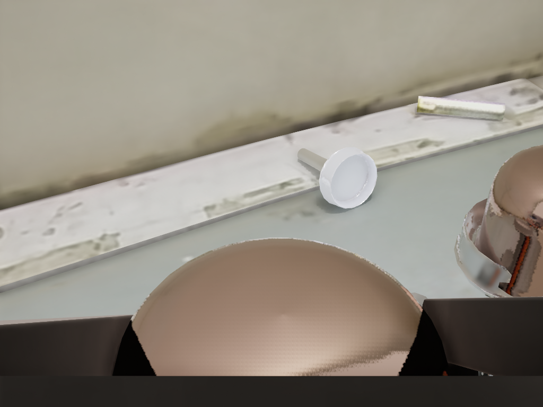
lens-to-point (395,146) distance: 0.62 m.
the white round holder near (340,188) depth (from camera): 0.55 m.
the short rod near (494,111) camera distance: 0.65 m.
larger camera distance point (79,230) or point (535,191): Point (79,230).
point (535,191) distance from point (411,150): 0.41 m.
